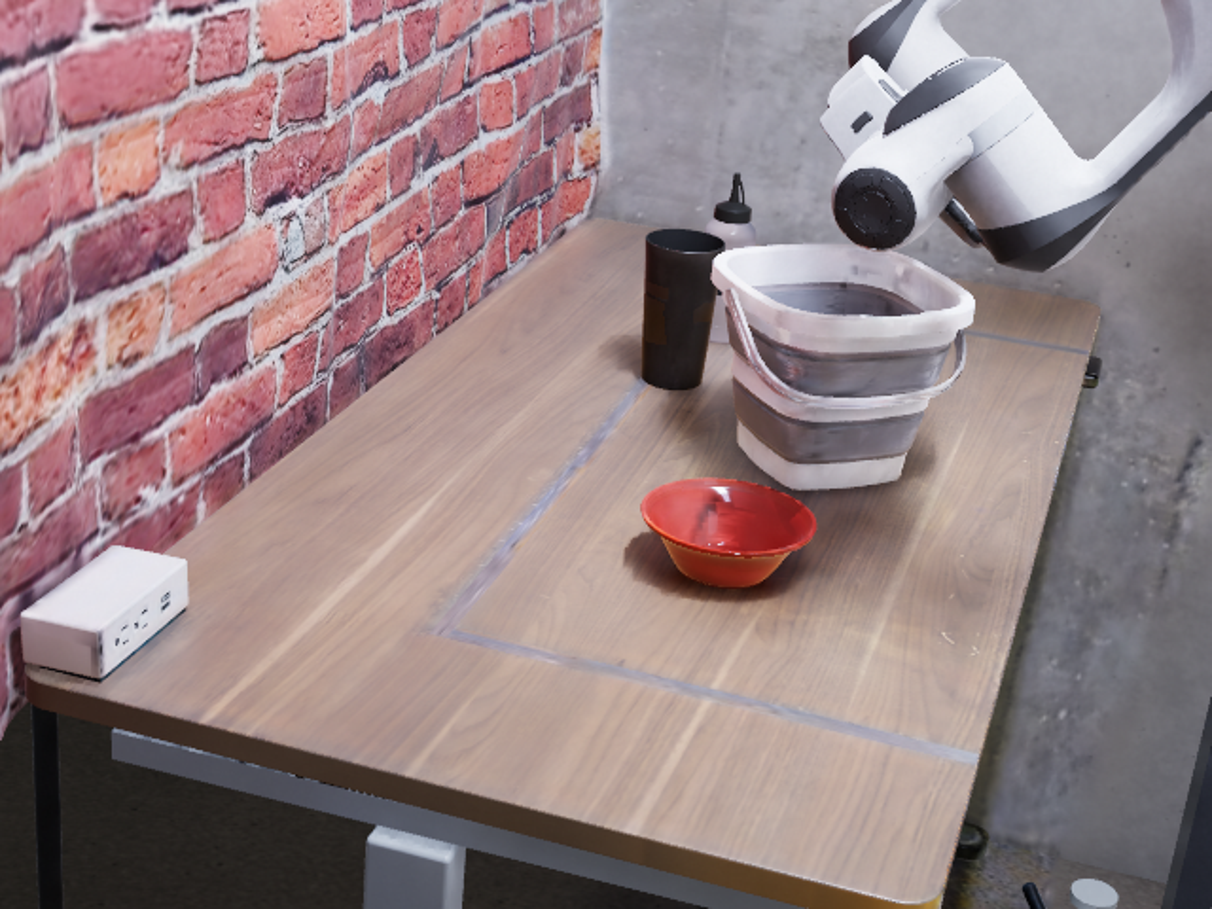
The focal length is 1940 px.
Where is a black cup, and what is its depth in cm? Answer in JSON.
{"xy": [677, 328], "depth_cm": 217.1}
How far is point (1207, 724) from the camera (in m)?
2.31
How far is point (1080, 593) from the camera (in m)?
2.80
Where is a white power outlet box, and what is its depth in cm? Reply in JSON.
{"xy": [146, 582], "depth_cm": 157.7}
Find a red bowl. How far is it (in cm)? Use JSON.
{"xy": [745, 536], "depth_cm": 183.3}
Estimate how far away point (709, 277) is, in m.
2.15
